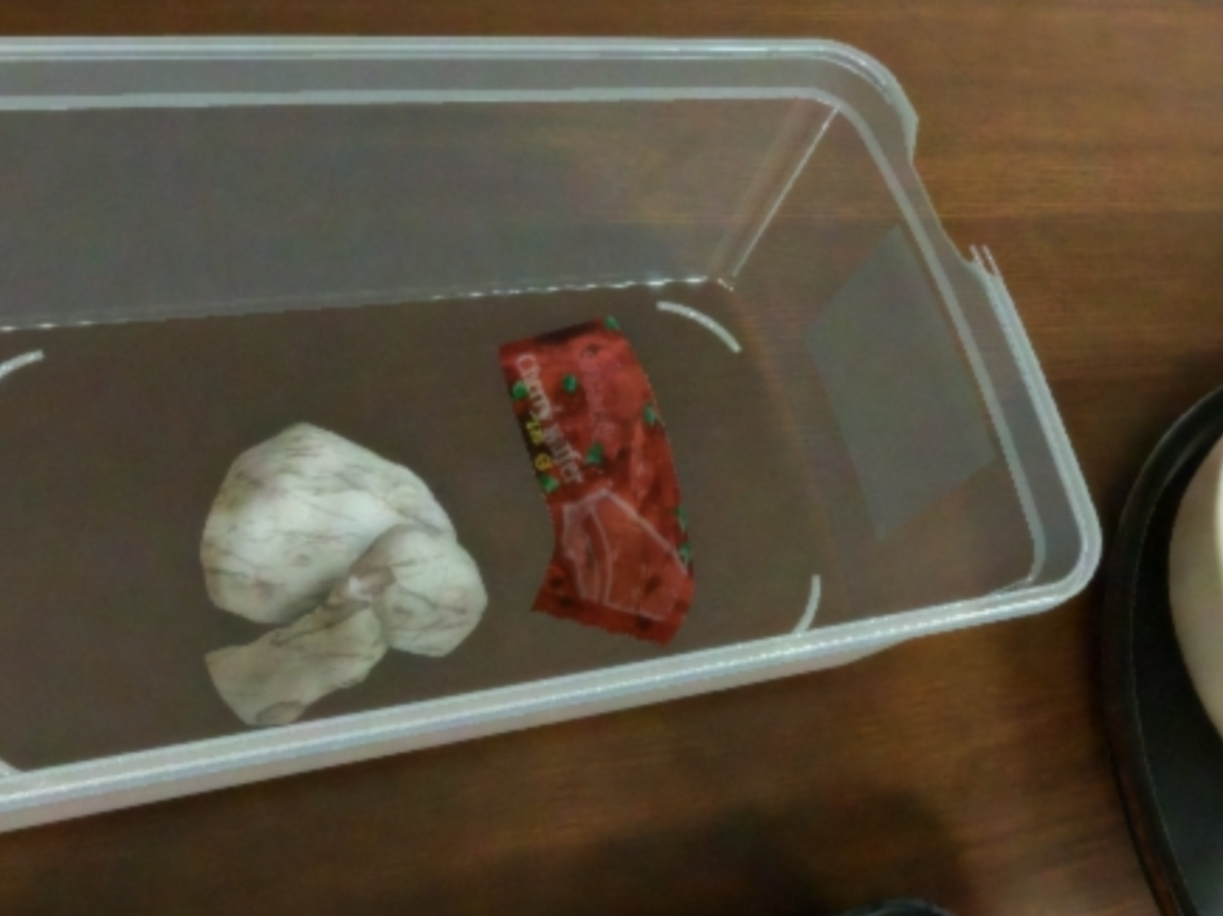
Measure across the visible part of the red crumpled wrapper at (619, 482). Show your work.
Actual size ≈ 4.4 cm
Edge pixels: (541, 492), (675, 475)
Size in pixels = √((675 - 541)² + (492 - 475)²) = 135 px
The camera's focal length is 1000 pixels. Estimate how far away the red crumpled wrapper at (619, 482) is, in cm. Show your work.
Depth = focal length × actual size / size in pixels = 1000 × 4.4 / 135 = 32.6 cm
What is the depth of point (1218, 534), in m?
0.32
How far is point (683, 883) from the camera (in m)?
0.30
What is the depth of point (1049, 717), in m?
0.35
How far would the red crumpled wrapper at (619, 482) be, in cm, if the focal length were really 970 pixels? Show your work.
Depth = focal length × actual size / size in pixels = 970 × 4.4 / 135 = 31.6 cm
